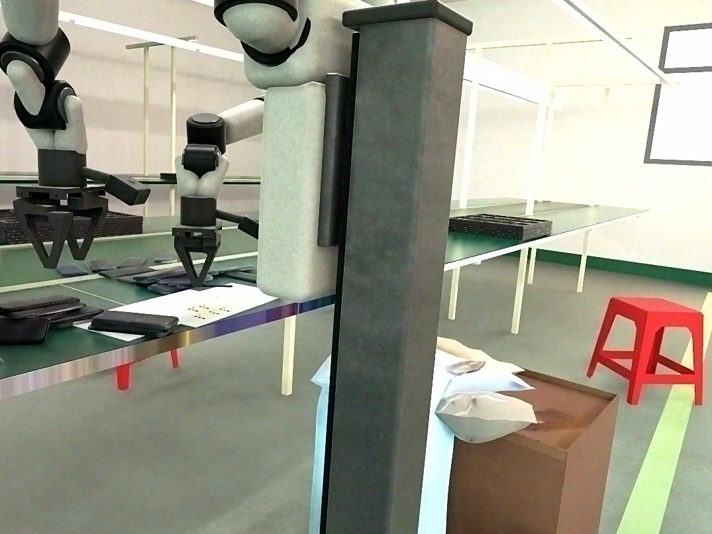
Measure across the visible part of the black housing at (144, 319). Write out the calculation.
Real size ≈ 11.8 cm
Opposite edges: (96, 315), (175, 323)
Apparent size = √((175 - 96)² + (323 - 315)²) = 79 px
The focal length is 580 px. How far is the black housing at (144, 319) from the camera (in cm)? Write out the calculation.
Distance = focal length · real size / apparent size = 580 · 11.8 / 79 = 86.6 cm
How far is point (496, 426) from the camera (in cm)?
111.0
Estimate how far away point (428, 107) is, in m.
0.662
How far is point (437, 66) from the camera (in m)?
0.665
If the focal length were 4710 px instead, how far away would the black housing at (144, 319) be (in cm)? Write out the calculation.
Distance = focal length · real size / apparent size = 4710 · 11.8 / 79 = 703.5 cm
